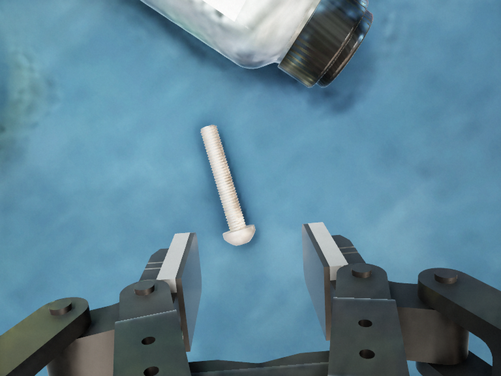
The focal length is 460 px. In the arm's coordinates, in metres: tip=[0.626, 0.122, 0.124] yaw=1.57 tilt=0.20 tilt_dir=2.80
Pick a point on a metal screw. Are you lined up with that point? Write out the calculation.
Metal screw: pixel (220, 172)
Where the gripper would land: (242, 236)
Error right in the picture ~ -0.007 m
Error up in the picture ~ 0.028 m
Picture right, in the arm's axes = (cos(yaw), sin(yaw)) = (cos(1.57), sin(1.57)) = (0.001, 1.000)
Picture up, in the arm's axes = (-sin(yaw), cos(yaw)) = (-1.000, 0.001)
Move = error right * picture right + error up * picture up = -0.007 * (0.001, 1.000) + 0.028 * (-1.000, 0.001) = (-0.028, -0.007) m
Goal = tip + move = (0.626, 0.122) + (-0.028, -0.007) = (0.598, 0.115) m
Length of the move = sqrt((-0.028)**2 + (-0.007)**2) = 0.029 m
Lined up (within 0.02 m)? 0.029 >= 0.02, so no
